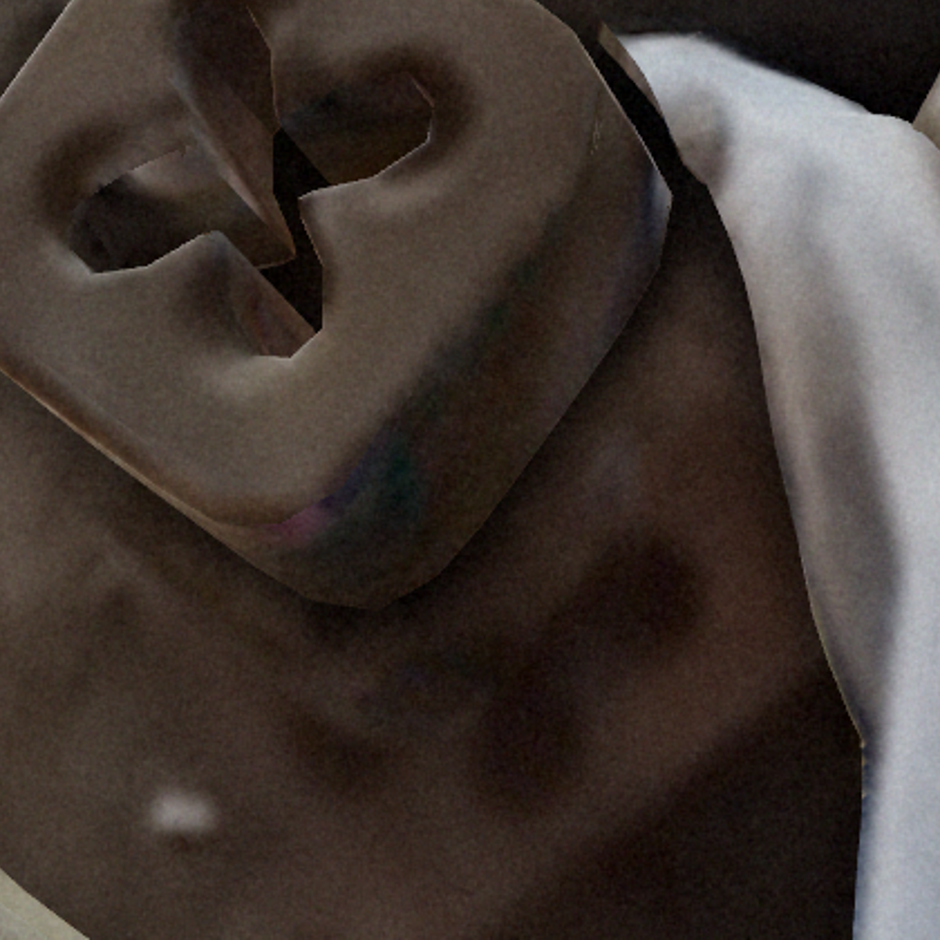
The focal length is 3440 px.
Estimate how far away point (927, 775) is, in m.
0.222
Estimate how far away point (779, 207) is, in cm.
25.0
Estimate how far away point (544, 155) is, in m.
0.252
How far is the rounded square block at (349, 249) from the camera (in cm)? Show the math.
Real span ≈ 5.0 cm
Edges: (49, 31), (568, 409)
Apparent span = √((568 - 49)² + (409 - 31)²) = 642 px
Depth = focal length × real span / apparent span = 3440 × 5.0 / 642 = 26.8 cm
